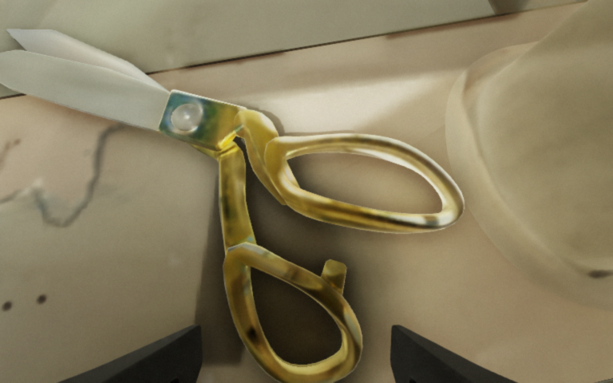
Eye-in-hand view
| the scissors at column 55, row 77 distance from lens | 12.0 cm. |
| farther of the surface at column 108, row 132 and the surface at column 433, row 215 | The surface at column 108, row 132. |
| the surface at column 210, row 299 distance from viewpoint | 10.2 cm. |
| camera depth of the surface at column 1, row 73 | 12.2 cm. |
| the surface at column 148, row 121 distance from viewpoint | 11.2 cm. |
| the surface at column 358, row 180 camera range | 11.5 cm. |
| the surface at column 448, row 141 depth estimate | 12.0 cm. |
